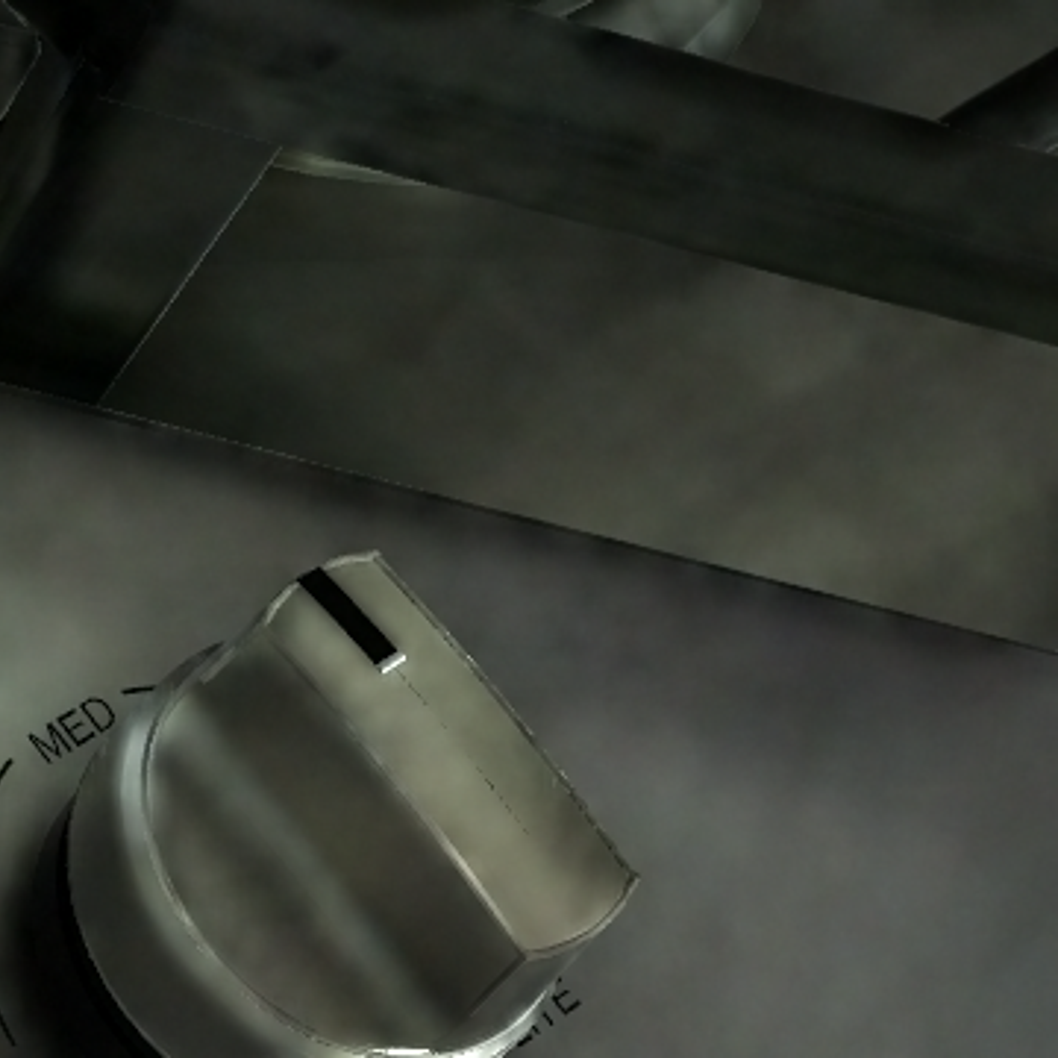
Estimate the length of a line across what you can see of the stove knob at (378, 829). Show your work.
Real span ≈ 4.1 cm
Opposite edges: (134, 1025), (519, 717)
Span in pixels = √((519 - 134)² + (1025 - 717)²) = 493 px
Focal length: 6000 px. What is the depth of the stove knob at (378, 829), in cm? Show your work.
Distance from the camera = focal length · real span / span in pixels = 6000 · 4.1 / 493 = 49.9 cm
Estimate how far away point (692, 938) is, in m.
0.54
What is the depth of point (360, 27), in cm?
53.4
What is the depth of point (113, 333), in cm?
55.8
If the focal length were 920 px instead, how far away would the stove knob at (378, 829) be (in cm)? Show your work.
Distance from the camera = focal length · real span / span in pixels = 920 · 4.1 / 493 = 7.7 cm
